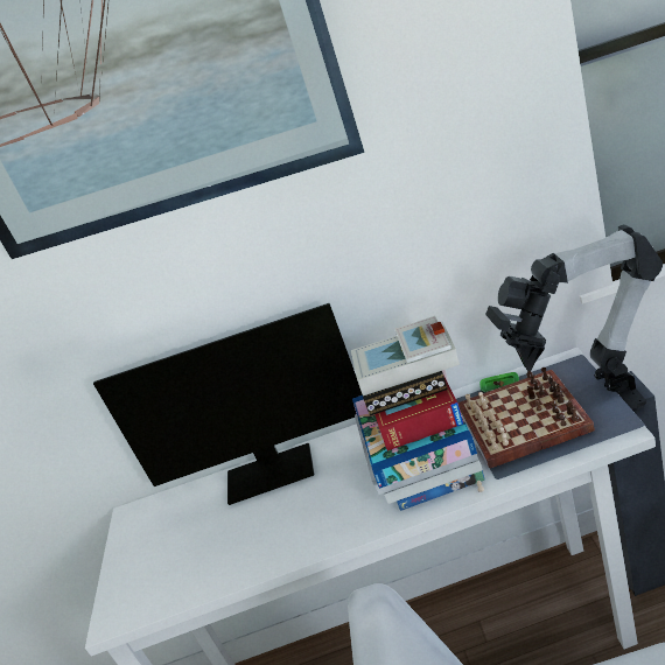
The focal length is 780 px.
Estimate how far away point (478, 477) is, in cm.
187.7
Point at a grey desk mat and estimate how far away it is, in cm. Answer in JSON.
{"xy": [606, 413], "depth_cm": 198.3}
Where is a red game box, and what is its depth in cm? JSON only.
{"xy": [400, 418], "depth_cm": 179.0}
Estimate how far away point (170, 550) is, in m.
1.959
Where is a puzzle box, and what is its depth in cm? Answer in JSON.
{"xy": [394, 469], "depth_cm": 176.1}
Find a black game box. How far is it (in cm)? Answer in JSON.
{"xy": [429, 386], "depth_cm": 182.5}
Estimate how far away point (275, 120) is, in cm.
177.6
